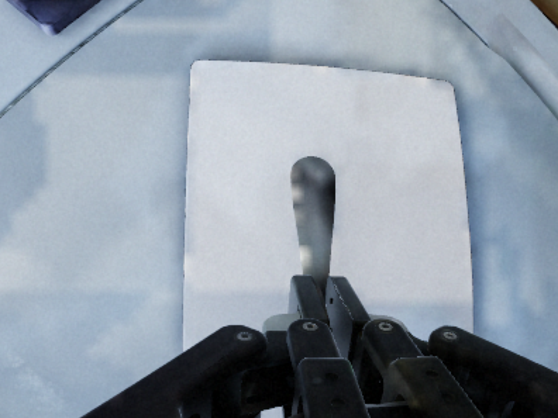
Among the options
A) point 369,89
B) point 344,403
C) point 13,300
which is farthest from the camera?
point 369,89

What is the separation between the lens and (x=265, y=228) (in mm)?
239

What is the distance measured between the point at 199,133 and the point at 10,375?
162mm

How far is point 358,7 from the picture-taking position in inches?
11.47

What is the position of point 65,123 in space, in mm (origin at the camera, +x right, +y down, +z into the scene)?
(-117, -50, 247)

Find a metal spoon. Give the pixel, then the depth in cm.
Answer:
[312, 234], 18.0 cm

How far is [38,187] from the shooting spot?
236 mm

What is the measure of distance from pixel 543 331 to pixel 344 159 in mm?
164

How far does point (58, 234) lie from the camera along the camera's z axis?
0.231 m

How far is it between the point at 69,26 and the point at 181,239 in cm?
15.4

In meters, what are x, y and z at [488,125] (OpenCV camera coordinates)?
(0.134, -0.055, 0.288)

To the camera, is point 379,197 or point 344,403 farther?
point 379,197

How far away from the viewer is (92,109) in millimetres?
251

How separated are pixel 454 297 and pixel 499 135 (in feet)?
0.372

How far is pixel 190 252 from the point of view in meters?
0.230

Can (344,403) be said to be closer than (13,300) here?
Yes

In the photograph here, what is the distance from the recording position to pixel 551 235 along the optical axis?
27.9 cm

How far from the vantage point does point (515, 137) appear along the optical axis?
291mm
